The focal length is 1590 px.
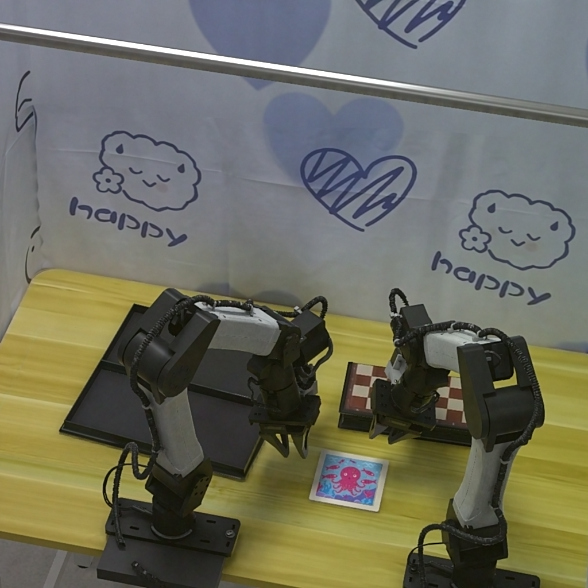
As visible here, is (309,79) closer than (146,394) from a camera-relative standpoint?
Yes

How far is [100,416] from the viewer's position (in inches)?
103.06

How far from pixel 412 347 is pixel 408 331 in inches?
2.95

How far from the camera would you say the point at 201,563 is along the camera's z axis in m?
2.381

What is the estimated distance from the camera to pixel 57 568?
3.096 meters

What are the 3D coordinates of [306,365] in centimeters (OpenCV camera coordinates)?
(1.9, 11.3, 250.4)

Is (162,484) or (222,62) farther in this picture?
(162,484)

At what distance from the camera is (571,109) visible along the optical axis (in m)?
1.682

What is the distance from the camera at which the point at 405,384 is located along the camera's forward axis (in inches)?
95.32

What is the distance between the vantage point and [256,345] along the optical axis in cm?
229.4

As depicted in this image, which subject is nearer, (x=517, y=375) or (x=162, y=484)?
(x=517, y=375)

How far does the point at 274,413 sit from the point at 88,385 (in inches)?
15.05

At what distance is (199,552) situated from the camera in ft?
7.862

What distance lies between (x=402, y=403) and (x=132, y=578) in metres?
0.483

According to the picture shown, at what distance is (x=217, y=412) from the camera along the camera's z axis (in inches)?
103.78

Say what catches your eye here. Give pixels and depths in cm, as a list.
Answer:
- puzzle tray (350, 505): 249.6 cm

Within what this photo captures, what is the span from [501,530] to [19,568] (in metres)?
1.416

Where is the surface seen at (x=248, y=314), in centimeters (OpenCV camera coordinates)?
(-6.5, 3.0, 227.2)
